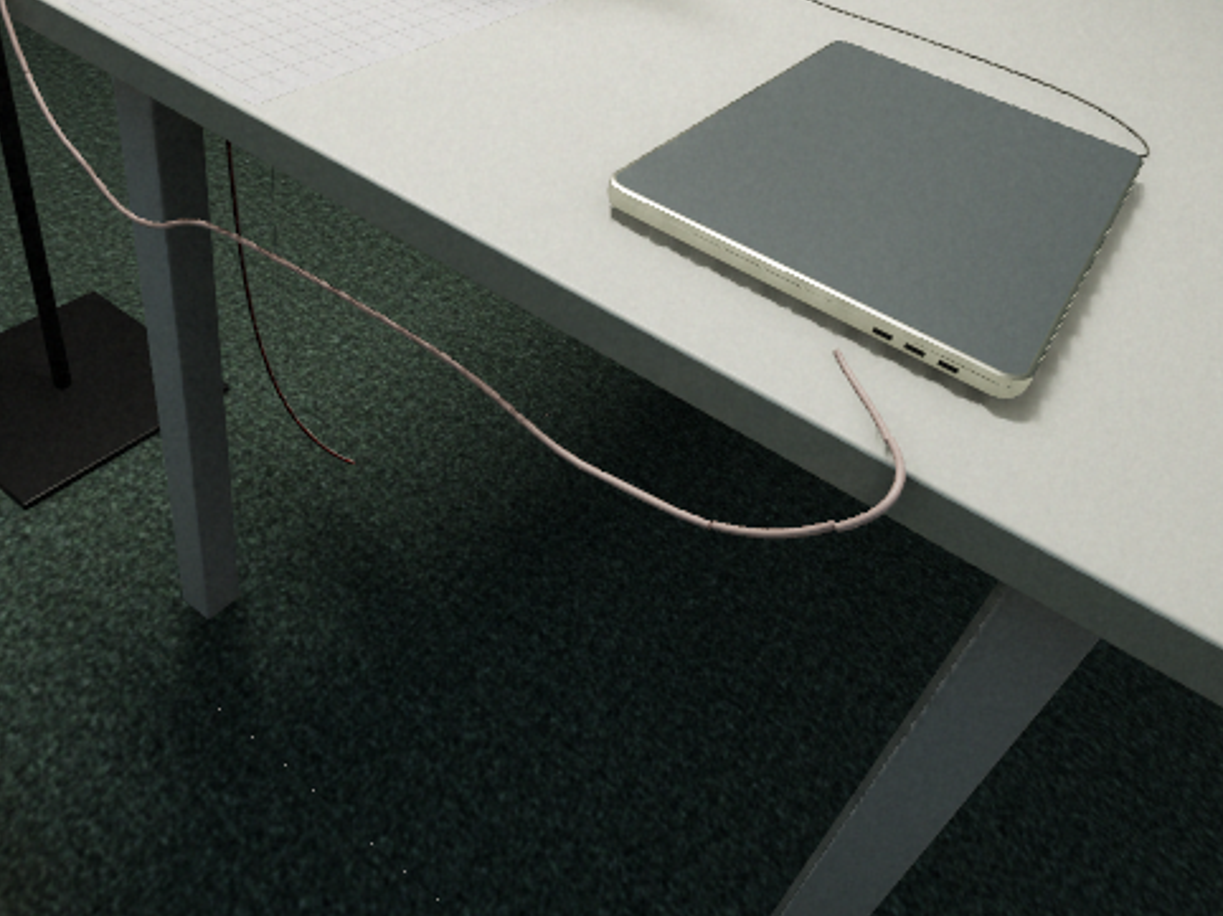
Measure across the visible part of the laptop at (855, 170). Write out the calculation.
Actual span ≈ 21.0 cm
Edge pixels: (725, 105), (1080, 282)
Span in the image = sqrt((1080 - 725)^2 + (282 - 105)^2) = 397 px
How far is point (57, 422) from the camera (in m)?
1.269
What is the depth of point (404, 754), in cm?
101.5
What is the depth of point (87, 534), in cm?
116.0
